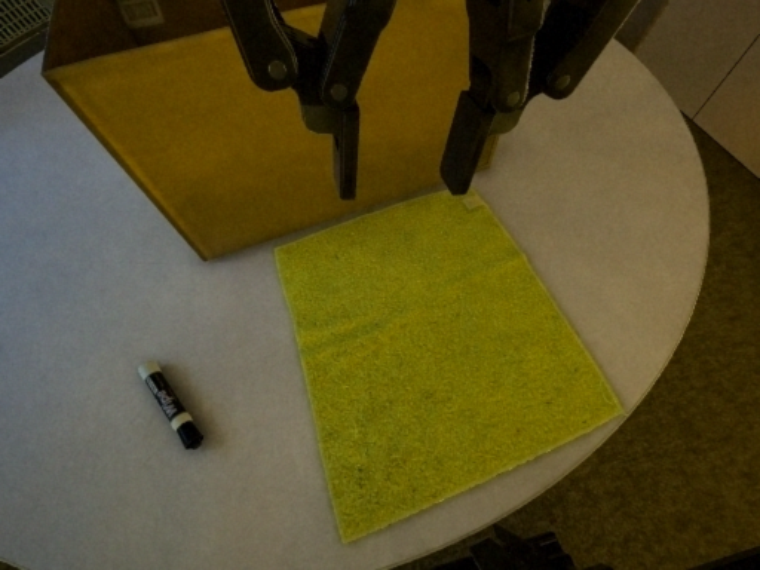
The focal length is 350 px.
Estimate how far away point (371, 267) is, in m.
0.472
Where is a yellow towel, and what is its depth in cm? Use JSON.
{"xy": [465, 364], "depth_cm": 39.9}
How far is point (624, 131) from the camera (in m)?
0.586
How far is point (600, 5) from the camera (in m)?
0.110
